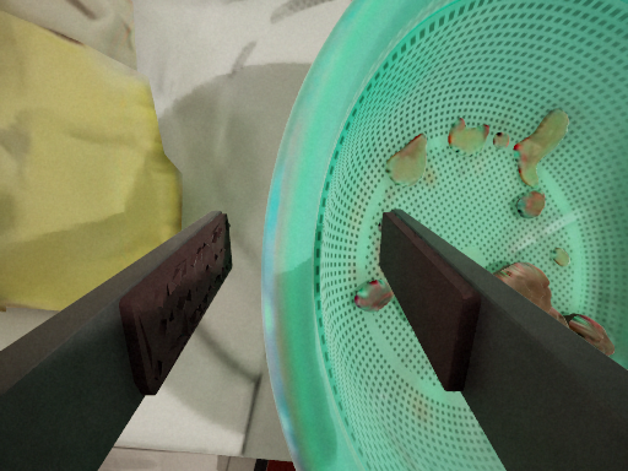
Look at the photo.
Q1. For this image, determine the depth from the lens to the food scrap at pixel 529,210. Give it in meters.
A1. 0.209

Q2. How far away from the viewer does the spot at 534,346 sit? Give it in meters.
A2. 0.035

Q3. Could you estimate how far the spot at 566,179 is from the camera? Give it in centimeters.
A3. 21.6

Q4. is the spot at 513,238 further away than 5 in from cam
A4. yes

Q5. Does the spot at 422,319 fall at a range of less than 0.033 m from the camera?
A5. no

